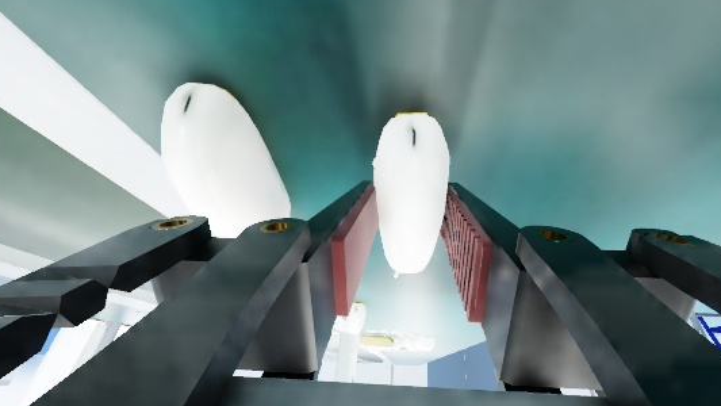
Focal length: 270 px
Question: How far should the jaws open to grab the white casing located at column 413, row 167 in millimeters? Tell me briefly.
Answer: Around 27 millimeters across.

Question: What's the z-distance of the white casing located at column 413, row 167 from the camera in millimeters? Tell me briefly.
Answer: It's about 90 millimeters away.

